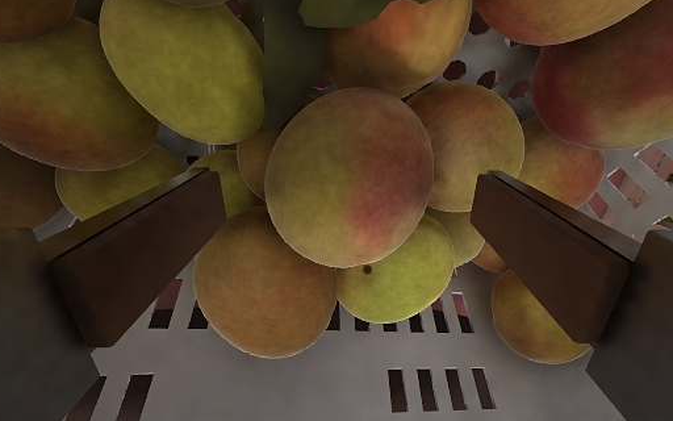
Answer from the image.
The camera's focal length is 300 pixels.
Depth of the spot at pixel (472, 180) from the viewer? Give it in centimeters. Just the number.
Answer: 11.1
What's the distance from my viewpoint to the leaf seen at (289, 30)? Give it in centimeters. Just the number.
Answer: 8.9
how far apart the leaf seen at (289, 30) and the spot at pixel (289, 321)
Give it in centimeters. Just the number.
Answer: 9.5
Hey, which is nearer the camera, the spot at pixel (410, 396) or the peach seen at (171, 75)?
Answer: peach seen at (171, 75)
